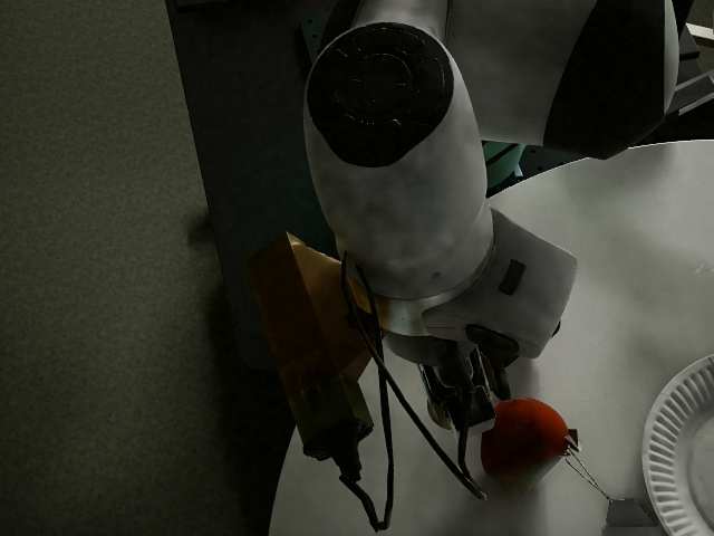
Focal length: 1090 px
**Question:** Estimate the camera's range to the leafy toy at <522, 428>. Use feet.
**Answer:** 2.8 feet

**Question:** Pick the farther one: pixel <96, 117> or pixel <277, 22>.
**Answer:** Pixel <96, 117>

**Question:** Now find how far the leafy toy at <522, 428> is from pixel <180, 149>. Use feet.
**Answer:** 5.6 feet

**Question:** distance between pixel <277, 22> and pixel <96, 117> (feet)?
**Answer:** 4.0 feet

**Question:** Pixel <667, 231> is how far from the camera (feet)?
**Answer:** 3.4 feet

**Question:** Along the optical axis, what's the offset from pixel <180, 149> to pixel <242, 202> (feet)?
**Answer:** -4.0 feet

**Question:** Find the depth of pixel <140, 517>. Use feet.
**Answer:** 6.5 feet

